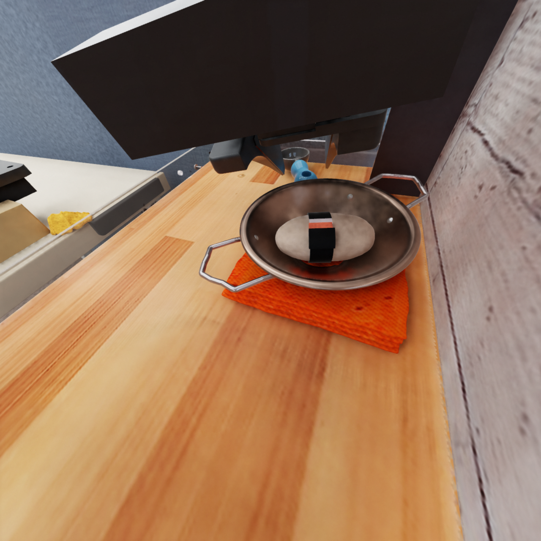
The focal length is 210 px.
> Measure the straight-line distance from the rice ball at [319, 236] to point [34, 168].
The estimated distance from point [34, 168] to the rice ball at [319, 236] is 598 mm.
> Tell me the distance from the camera to the silver metal container at [256, 240].
The silver metal container at [256, 240] lies at roughly 131 mm from the camera.
> Tell me if the rice ball at [319, 236] is beyond 61 mm from the camera. True or false?
true
> Where along the depth axis is point [295, 261], counting from the camera?
Along the camera's viewing axis, point [295, 261] is 142 mm out.
> Give me the depth of point [321, 316].
Along the camera's viewing axis, point [321, 316] is 116 mm out.
